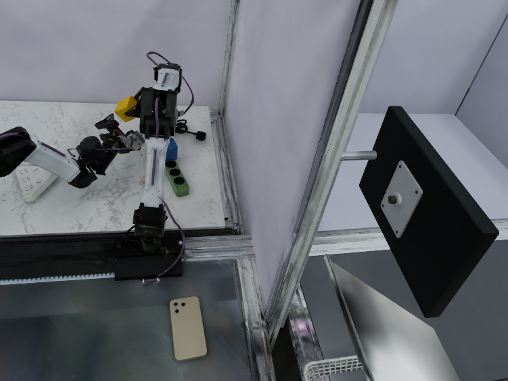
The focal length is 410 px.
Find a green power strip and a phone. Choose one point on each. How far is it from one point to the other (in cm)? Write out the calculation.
Green power strip: pixel (178, 186), depth ~ 141.9 cm
Phone: pixel (194, 338), depth ~ 103.1 cm
Difference in the image plane ~ 35.1 cm
Depth difference = 141.9 - 103.1 = 38.8 cm
Total distance = sqrt(difference in the image plane**2 + depth difference**2) = sqrt(35.1**2 + 38.8**2) = 52.3 cm
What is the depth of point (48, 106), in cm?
170.9
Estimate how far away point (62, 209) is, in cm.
130.3
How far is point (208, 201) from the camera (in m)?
1.425
